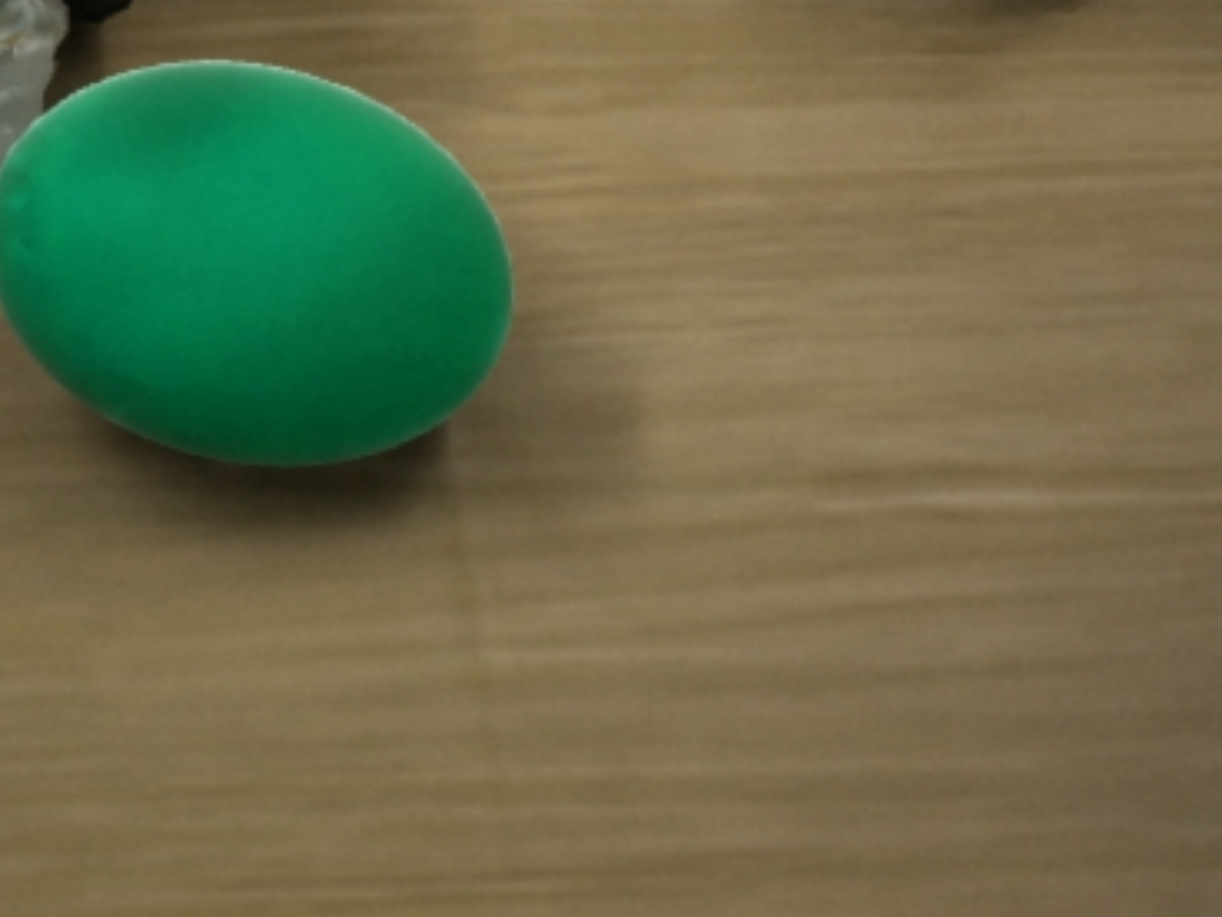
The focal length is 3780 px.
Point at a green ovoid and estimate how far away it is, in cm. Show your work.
Location: (197, 270)
Edge pixels: (185, 451), (310, 76)
Size in pixels = sqrt((310 - 185)^2 + (451 - 76)^2) = 395 px
Real size: about 5.3 cm
Distance from the camera = focal length * real size / size in pixels = 3780 * 5.3 / 395 = 50.7 cm
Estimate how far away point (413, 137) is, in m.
0.50
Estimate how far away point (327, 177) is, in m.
0.49
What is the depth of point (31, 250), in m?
0.50
